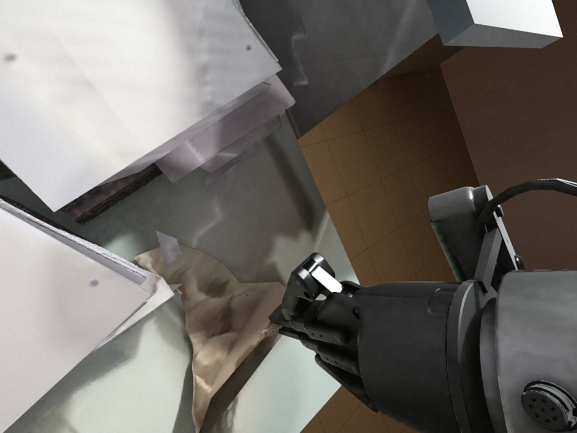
[request] Depth estimate for the point at column 98, row 336, please. I need it in centimetres. Reply in plain English.
[reply] 15.9 cm or so.
[request] Find out if the point at column 28, row 27 is farther than 6.3 cm from the camera
Return a boolean.
[reply] True
[request] Let me know how far beyond the point at column 9, row 42 the point at column 417, row 194 sits along the viewing direction. I need it in centimetres. Reply in plain English.
[reply] 168.0 cm, approximately.
[request] Distance of the point at column 335, row 428 relative to the point at column 196, row 5, in centimetres? Reply in plain English.
[reply] Estimated: 161.3 cm.
